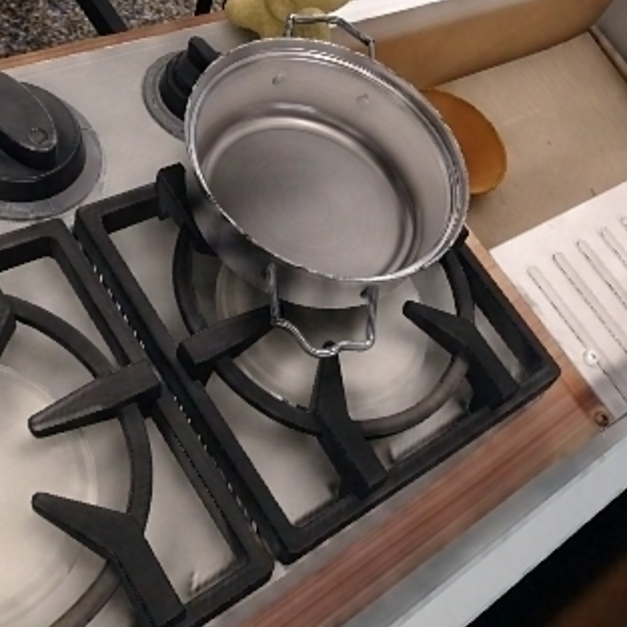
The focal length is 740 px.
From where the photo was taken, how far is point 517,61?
56.4 centimetres

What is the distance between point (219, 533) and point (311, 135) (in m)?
0.152

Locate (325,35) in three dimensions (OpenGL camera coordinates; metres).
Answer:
(0.005, 0.114, -0.314)

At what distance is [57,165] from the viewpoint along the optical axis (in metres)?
0.257

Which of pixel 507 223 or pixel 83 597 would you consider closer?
pixel 83 597

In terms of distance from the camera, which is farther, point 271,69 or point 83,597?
point 271,69

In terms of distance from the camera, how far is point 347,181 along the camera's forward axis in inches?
11.11

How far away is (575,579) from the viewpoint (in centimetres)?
12.0

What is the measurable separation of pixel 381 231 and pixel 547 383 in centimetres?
8.6

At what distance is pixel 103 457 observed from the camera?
0.742 ft

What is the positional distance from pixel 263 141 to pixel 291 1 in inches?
2.54

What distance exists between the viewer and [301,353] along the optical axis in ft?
0.849

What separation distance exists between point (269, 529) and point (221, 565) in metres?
0.018

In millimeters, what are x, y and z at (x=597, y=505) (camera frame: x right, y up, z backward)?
(34, -23, -88)

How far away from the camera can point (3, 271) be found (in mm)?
245

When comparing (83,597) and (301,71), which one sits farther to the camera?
(301,71)

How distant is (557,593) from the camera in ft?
0.390
